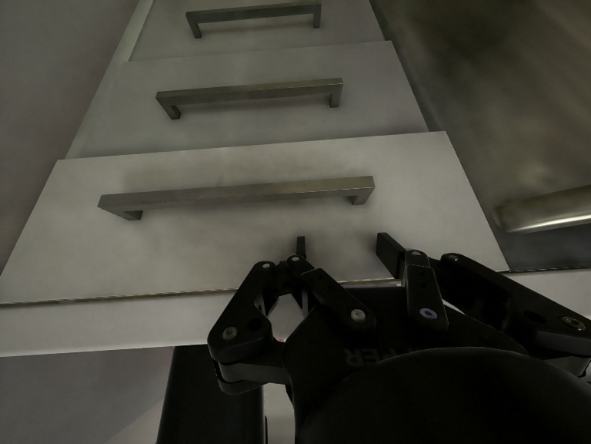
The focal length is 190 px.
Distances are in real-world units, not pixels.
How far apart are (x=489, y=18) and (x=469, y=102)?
0.792ft

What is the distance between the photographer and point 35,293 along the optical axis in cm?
16.7

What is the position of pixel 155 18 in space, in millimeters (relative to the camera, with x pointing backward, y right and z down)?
(-388, -287, -418)

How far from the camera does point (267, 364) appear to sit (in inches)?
2.71

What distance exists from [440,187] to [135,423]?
0.60 m

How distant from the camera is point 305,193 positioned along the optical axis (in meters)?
0.16

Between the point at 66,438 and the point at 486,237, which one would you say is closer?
the point at 486,237

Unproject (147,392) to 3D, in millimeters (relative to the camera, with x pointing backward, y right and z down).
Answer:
(-352, -277, 318)

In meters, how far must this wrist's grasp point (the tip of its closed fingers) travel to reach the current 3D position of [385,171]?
0.09

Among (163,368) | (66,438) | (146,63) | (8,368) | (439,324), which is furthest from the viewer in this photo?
(163,368)

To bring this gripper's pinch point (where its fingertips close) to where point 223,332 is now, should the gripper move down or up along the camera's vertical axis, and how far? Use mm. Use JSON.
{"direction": "down", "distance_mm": 24}

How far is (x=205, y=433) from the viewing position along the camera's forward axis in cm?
19.5

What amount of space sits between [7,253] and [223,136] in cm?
26.3

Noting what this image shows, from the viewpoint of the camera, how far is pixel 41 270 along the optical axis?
0.17 meters

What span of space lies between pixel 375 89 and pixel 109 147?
37.6cm

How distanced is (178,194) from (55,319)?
0.499 feet

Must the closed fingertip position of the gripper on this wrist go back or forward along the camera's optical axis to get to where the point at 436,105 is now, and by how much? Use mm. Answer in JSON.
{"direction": "forward", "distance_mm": 86}

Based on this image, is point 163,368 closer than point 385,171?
No

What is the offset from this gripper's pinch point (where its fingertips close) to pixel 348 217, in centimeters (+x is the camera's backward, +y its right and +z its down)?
(-1.0, 1.1, -2.2)

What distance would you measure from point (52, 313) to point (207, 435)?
0.19 meters

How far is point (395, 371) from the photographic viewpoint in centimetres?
3.7

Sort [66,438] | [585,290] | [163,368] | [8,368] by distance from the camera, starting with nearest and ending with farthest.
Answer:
[585,290], [8,368], [66,438], [163,368]

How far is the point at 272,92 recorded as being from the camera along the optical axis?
238 mm

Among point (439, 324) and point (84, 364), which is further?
point (84, 364)

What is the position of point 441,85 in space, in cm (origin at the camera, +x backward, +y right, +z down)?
(-27.2, 21.0, -19.6)

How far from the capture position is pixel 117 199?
0.16m

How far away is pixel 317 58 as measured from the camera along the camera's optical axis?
30.3 cm
